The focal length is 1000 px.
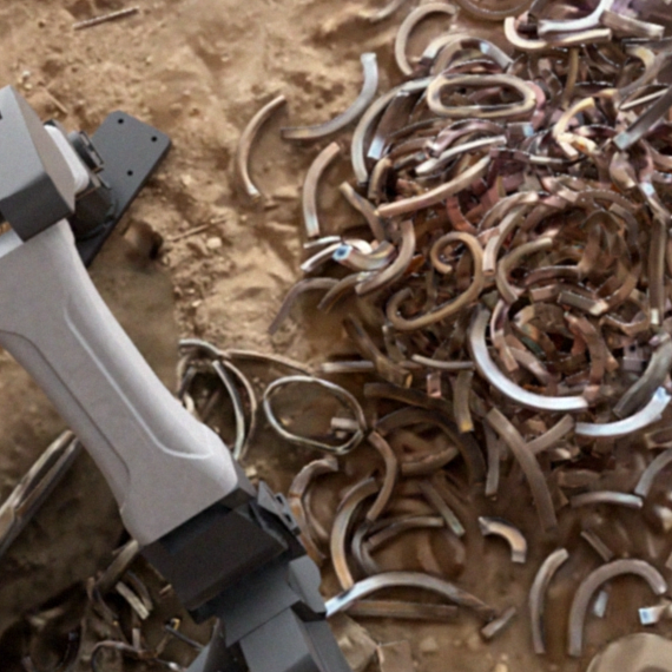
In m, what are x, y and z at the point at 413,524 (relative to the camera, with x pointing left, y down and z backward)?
(-0.063, 0.152, -0.815)

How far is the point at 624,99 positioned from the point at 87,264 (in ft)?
1.637

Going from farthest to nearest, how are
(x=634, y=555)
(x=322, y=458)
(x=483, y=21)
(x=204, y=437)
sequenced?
(x=483, y=21), (x=322, y=458), (x=634, y=555), (x=204, y=437)

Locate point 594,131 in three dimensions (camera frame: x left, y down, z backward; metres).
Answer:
(-0.216, -0.171, -0.821)

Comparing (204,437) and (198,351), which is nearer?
(204,437)

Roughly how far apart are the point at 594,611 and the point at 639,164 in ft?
1.159

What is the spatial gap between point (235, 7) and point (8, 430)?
0.457 metres

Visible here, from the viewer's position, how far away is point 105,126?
951 mm

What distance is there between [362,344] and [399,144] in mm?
193

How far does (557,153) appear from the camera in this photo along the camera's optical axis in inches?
32.66

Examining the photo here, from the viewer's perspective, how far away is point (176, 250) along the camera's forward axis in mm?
924

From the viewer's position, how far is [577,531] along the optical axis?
0.798 m

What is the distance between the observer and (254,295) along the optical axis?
0.907 meters

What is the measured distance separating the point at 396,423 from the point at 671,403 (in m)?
0.223

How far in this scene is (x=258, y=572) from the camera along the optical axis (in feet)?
2.030

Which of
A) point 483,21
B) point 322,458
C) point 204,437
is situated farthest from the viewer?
point 483,21

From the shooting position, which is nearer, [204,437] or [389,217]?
[204,437]

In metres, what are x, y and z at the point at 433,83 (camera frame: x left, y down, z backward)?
(-0.088, -0.230, -0.897)

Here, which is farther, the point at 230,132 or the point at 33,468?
the point at 230,132

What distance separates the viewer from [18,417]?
2.949ft

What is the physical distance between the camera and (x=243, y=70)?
965 millimetres

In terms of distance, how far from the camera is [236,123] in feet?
3.123

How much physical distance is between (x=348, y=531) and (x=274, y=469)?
0.275ft
